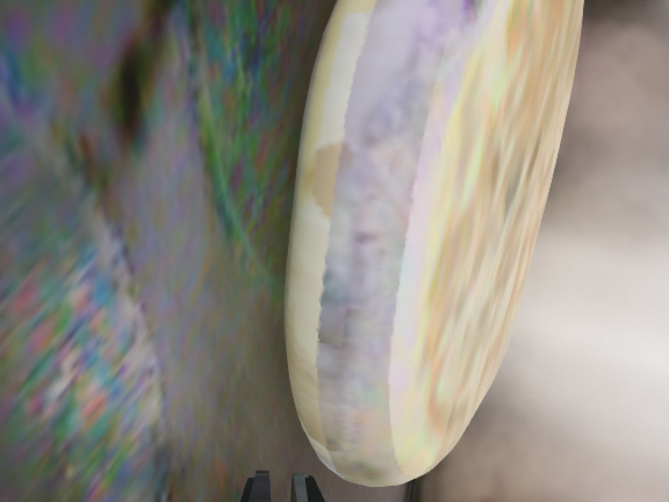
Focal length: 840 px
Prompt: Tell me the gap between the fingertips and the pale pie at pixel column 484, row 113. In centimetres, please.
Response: 5.8 centimetres

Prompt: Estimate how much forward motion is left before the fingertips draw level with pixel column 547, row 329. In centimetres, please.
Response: 11.2 centimetres

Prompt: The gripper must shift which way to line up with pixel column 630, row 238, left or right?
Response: right

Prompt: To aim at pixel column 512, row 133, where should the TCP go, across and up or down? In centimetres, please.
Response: right 4.1 centimetres / up 2.9 centimetres

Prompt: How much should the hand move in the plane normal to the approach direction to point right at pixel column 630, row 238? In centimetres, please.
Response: right 10.3 centimetres / down 3.1 centimetres

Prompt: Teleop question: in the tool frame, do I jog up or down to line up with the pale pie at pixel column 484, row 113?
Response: up

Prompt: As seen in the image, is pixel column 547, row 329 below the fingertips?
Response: no

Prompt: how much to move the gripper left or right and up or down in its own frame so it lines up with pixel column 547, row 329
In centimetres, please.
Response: right 8.2 centimetres / down 5.6 centimetres

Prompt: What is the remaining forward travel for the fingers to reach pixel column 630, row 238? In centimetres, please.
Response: 12.0 centimetres

